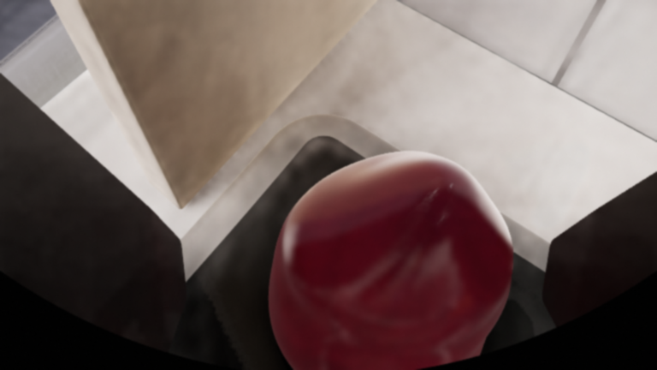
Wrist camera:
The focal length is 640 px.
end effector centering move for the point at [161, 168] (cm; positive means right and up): [-3.6, 1.2]
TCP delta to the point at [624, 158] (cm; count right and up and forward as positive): [5.7, 0.6, 3.4]
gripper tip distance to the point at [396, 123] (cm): 4.3
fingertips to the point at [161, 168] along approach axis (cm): 1.4
